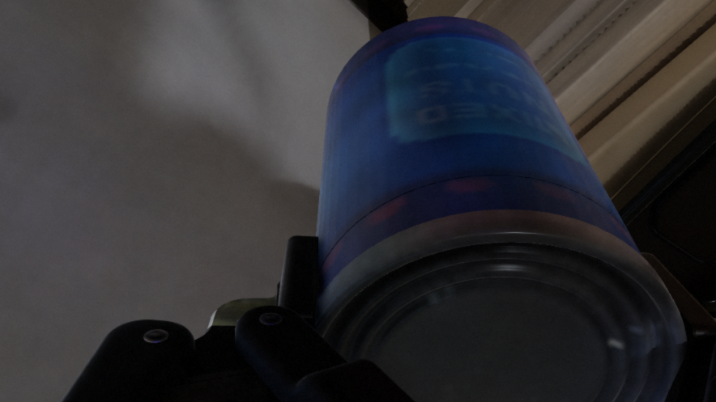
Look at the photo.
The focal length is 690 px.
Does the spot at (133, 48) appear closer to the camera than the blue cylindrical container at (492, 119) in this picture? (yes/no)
no
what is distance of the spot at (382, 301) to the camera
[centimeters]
Approximately 13 centimeters.
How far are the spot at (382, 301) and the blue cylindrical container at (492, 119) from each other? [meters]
About 0.05 meters apart.
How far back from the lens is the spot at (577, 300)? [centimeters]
Looks like 13 centimeters.
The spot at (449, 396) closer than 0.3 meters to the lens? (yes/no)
yes
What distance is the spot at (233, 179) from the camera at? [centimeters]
The depth is 41 centimeters.
